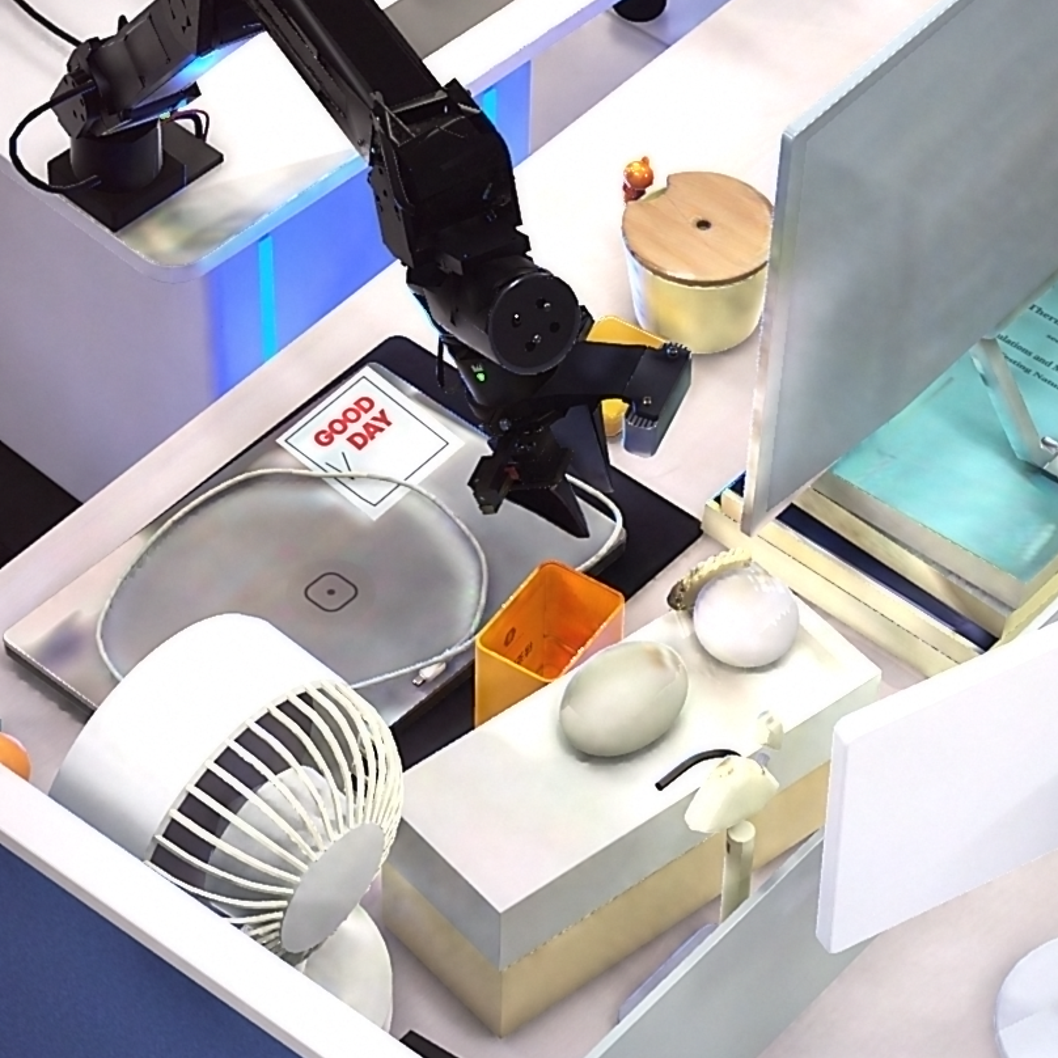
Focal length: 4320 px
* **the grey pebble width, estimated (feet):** 0.3
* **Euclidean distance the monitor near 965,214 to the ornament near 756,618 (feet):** 0.9
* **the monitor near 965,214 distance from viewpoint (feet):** 8.2
